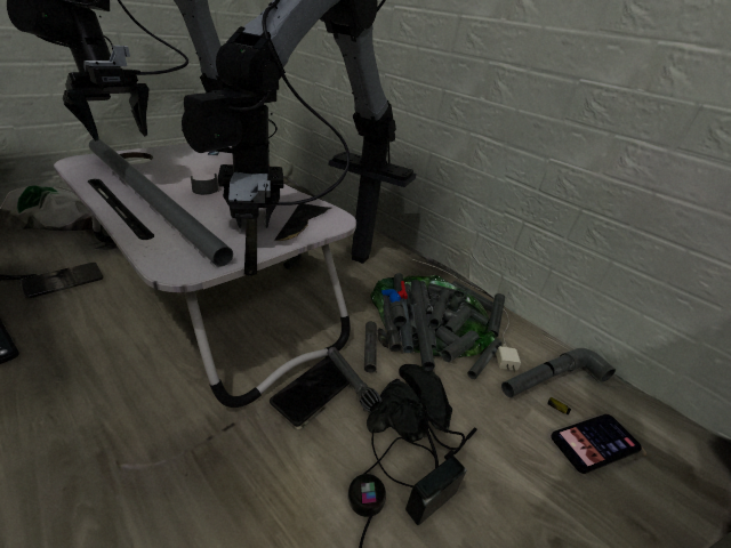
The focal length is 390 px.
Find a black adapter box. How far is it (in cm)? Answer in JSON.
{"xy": [428, 502], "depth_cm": 52.9}
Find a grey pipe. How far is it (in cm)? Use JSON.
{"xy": [368, 364], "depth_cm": 77.9}
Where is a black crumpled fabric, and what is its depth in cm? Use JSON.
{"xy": [400, 402], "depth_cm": 70.8}
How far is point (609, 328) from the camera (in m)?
0.862
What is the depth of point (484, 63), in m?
0.871
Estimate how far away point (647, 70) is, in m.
0.679
